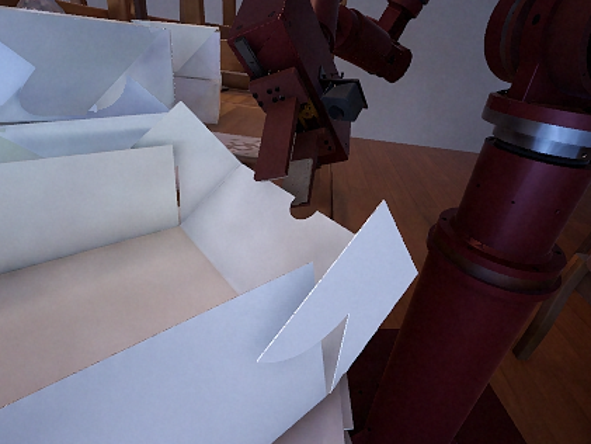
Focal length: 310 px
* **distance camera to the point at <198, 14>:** 776 millimeters
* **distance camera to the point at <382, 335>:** 843 millimeters
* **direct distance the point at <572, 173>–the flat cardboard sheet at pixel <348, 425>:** 290 millimeters
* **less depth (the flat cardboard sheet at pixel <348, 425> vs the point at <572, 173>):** The flat cardboard sheet at pixel <348, 425>
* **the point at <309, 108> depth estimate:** 240 millimeters
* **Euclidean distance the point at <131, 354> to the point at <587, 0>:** 342 millimeters
